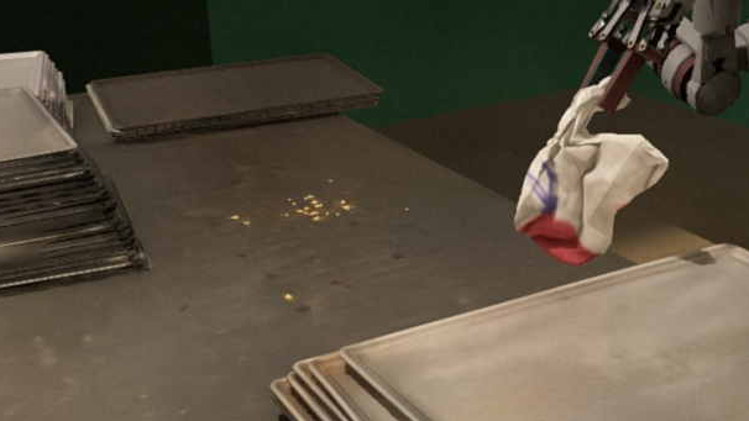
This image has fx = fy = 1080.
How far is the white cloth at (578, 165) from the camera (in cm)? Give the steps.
Real span ≈ 10.2 cm
Endpoints: (547, 142), (628, 202)
Span in the image = sqrt((628 - 547)^2 + (202 - 142)^2) = 101 px
Depth = focal length * real span / span in the image = 1080 * 10.2 / 101 = 109.1 cm
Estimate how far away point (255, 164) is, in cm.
163.6
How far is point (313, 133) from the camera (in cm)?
177.3
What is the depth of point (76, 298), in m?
1.22
